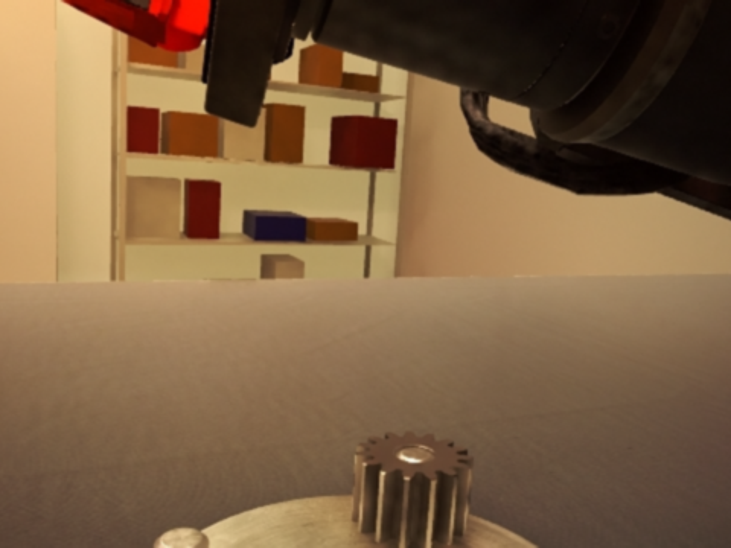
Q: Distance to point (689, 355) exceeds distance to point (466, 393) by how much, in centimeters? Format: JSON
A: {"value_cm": 12.8}
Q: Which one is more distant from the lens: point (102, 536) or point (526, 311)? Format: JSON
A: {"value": "point (526, 311)"}
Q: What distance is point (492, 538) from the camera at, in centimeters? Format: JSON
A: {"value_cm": 24.8}
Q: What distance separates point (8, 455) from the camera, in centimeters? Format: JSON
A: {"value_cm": 31.2}
